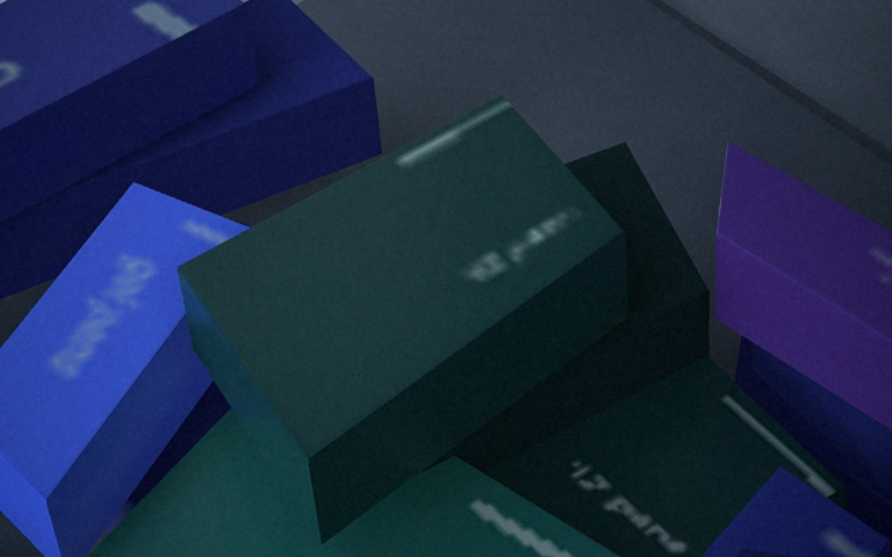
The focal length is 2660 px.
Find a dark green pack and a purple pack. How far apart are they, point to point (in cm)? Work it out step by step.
Dark green pack: pixel (500, 269), depth ≈ 56.7 cm
Purple pack: pixel (771, 281), depth ≈ 57.9 cm
Difference across the image ≈ 5.9 cm
Depth difference = 57.9 − 56.7 = 1.2 cm
Total distance = √(difference across the image² + depth difference²) = √(5.9² + 1.2²) = 6.0 cm
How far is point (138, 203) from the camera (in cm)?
61.9
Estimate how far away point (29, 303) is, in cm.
70.6
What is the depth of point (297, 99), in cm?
68.5
